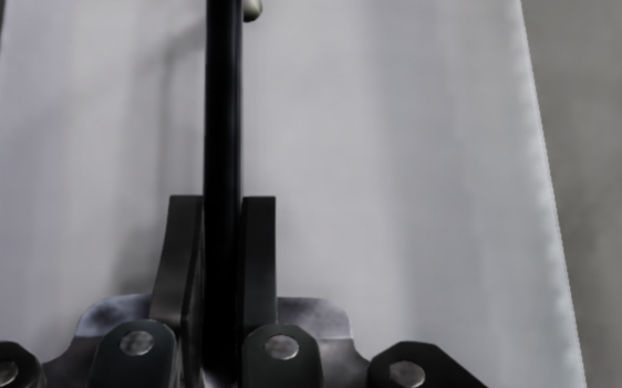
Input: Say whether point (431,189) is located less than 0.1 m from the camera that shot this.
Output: No.
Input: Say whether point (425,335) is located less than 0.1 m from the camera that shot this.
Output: No.
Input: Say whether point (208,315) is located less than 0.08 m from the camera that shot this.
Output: No.
